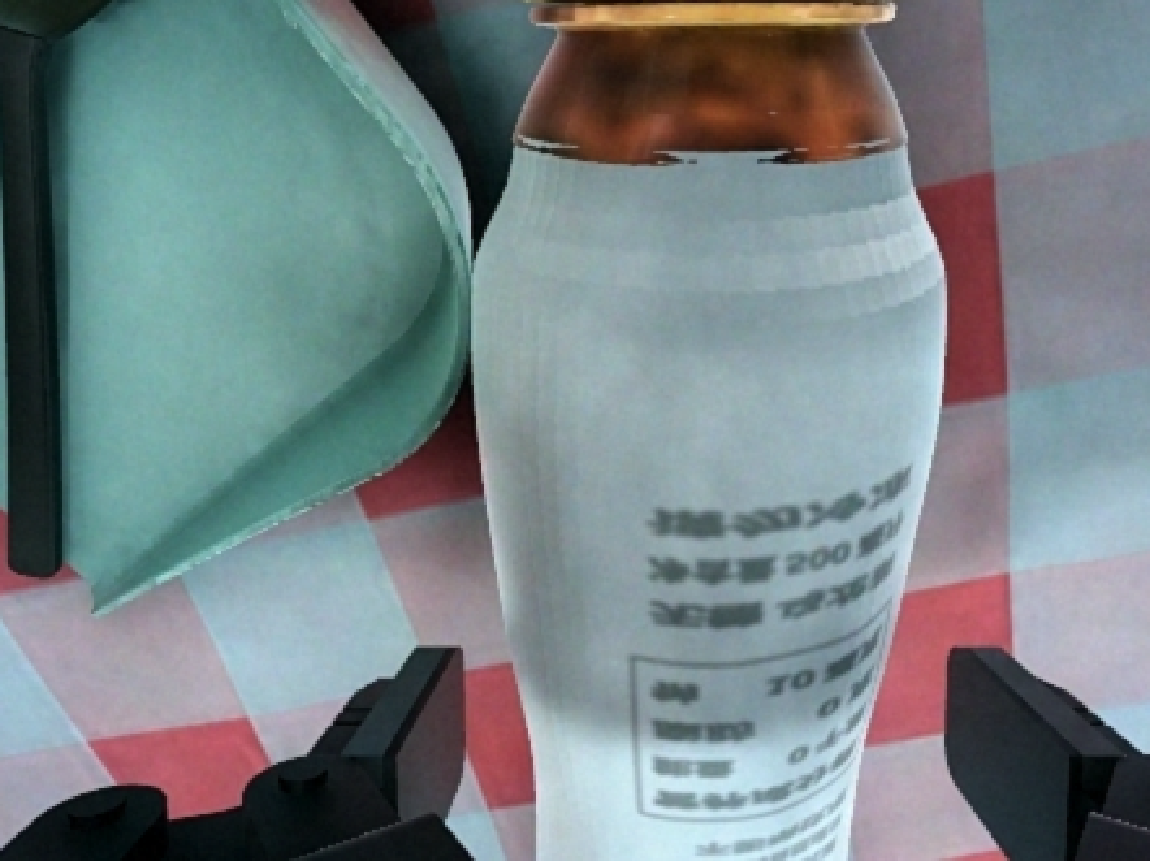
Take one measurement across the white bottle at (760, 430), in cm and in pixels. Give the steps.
True size ≈ 5.4 cm
Endpoints: (476, 430), (936, 430)
Apparent size = 936 − 476 = 460 px
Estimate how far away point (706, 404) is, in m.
0.08
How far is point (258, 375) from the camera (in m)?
0.14
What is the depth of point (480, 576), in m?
0.17
